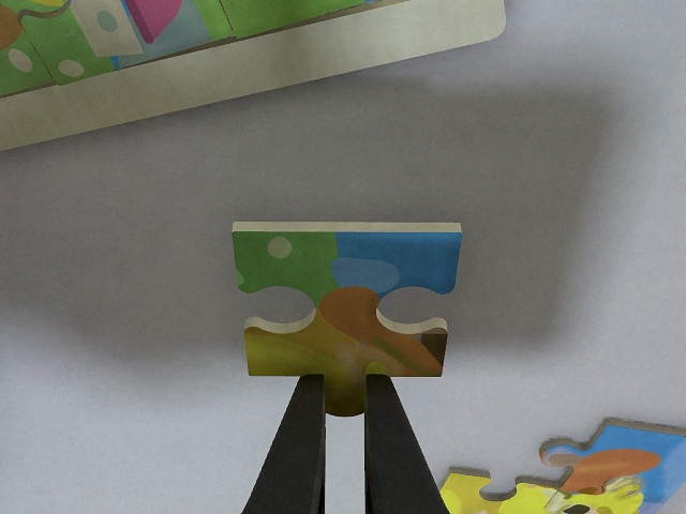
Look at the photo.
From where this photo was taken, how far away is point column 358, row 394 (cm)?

12.5 cm

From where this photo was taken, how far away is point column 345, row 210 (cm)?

14.7 cm

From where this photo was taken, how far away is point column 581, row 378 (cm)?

17.9 cm

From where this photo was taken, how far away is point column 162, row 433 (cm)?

19.5 cm

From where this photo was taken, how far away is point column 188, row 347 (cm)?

17.3 cm

